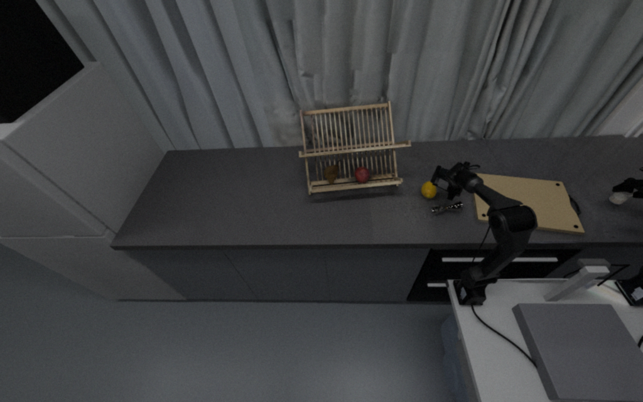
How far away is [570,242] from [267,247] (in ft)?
3.875

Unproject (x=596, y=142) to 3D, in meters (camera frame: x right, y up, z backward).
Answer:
(1.382, 0.295, -1.348)

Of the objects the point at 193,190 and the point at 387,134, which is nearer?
the point at 387,134

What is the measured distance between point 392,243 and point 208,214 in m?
0.828

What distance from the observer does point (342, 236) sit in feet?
3.641

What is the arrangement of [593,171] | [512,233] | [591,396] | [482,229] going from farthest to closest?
[593,171] > [482,229] > [591,396] > [512,233]

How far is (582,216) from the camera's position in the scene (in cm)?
108.5

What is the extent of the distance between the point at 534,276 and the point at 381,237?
850 mm

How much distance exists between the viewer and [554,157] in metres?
1.304

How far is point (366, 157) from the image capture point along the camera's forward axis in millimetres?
1240

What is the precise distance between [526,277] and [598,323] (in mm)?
452

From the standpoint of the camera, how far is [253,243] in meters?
1.121

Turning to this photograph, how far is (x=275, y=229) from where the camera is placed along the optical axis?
115.7cm

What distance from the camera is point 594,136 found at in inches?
54.11

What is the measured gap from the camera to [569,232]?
1.033m

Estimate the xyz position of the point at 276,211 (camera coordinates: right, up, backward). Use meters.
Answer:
(-0.204, -0.047, -1.220)

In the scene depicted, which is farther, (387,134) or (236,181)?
(236,181)
